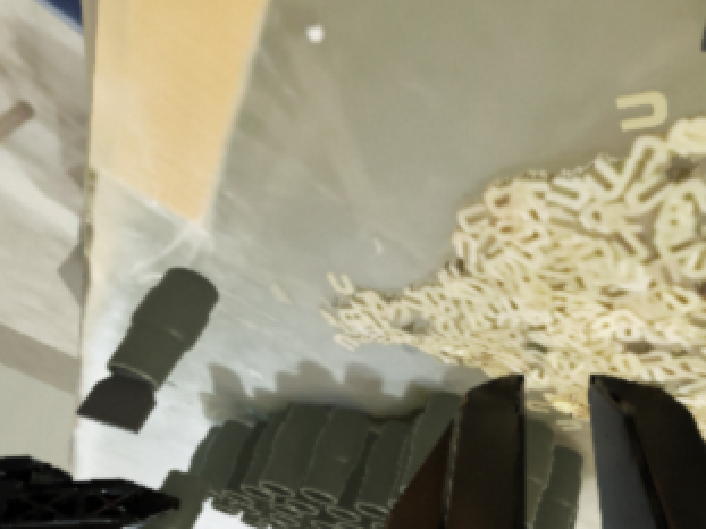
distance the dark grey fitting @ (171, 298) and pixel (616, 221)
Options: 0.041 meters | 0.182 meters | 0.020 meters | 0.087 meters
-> 0.182 meters
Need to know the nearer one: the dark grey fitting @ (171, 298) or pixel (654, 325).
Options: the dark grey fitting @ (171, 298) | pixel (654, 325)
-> pixel (654, 325)
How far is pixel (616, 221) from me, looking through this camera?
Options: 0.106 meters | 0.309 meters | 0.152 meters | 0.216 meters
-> 0.152 meters
